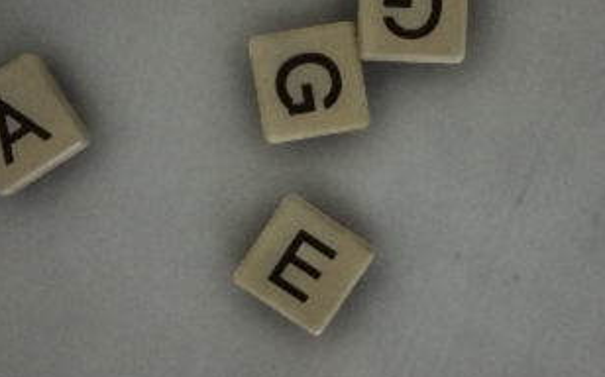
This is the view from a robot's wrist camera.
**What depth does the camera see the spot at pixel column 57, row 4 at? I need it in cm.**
About 16.7 centimetres.

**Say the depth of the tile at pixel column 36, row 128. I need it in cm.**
About 16.4 centimetres.

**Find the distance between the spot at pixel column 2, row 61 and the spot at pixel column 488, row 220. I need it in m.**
About 0.094 metres.

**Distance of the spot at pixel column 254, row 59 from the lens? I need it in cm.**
About 16.0 centimetres.

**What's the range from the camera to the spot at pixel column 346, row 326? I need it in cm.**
About 16.5 centimetres.

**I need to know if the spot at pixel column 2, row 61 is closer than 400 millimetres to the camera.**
Yes.

